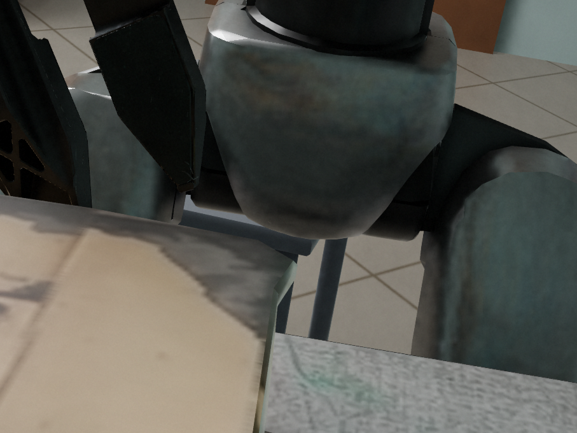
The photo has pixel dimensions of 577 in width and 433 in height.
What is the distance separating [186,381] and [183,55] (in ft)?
0.465

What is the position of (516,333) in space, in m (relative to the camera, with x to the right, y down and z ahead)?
(0.112, 0.058, 0.495)

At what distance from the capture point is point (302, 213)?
0.530 meters

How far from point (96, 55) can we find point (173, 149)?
3.7 centimetres

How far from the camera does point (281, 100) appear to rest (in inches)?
19.53

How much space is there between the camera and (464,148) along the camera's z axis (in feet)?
1.781

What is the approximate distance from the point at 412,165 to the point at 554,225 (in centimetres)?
7.6

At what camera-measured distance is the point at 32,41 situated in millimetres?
242

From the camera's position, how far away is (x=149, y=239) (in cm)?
22.2

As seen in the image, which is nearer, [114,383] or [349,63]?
[114,383]

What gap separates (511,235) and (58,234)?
0.325 metres

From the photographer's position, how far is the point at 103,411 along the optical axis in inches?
6.72

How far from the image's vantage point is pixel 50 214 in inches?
8.88

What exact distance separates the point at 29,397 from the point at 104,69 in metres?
0.157

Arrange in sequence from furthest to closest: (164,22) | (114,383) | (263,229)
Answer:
(263,229)
(164,22)
(114,383)

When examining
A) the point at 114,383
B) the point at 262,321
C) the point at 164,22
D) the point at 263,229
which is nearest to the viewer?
the point at 114,383

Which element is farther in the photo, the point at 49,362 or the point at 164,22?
the point at 164,22

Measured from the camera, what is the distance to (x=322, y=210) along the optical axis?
52.6 cm

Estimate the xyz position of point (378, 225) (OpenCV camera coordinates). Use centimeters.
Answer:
(4.9, 0.5, 54.7)

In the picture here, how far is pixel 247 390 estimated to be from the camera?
7.13 inches

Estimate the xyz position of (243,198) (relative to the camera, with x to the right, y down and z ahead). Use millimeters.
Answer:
(-24, -9, 536)

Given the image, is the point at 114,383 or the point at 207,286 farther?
the point at 207,286

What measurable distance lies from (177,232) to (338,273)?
1.087 m
